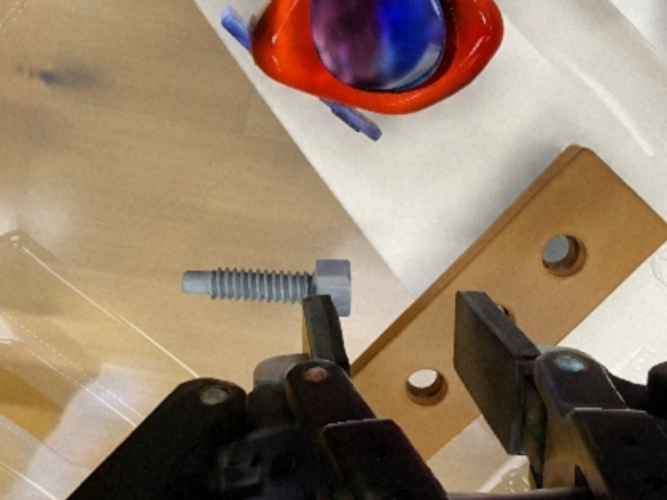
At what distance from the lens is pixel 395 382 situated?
22.3 centimetres

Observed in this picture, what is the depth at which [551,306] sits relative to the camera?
0.709ft

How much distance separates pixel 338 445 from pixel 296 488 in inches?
1.17

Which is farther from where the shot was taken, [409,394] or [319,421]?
[409,394]

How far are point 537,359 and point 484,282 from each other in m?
0.081

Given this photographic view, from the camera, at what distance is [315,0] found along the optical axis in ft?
0.522

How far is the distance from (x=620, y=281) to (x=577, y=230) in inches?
0.88

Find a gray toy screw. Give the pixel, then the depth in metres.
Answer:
(231,282), 0.206 metres

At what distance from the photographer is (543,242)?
0.209 meters

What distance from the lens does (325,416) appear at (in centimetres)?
11.1

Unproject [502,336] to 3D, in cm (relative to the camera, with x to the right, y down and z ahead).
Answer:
(3.5, 1.7, 14.5)

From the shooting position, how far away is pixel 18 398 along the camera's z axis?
1.149 feet

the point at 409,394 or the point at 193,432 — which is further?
the point at 409,394

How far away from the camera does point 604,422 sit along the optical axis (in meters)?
0.104

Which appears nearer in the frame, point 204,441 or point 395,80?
point 204,441

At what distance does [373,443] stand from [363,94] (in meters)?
0.100

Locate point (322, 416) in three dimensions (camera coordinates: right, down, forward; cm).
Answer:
(-0.2, 2.6, 11.1)

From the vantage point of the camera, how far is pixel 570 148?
0.673 feet
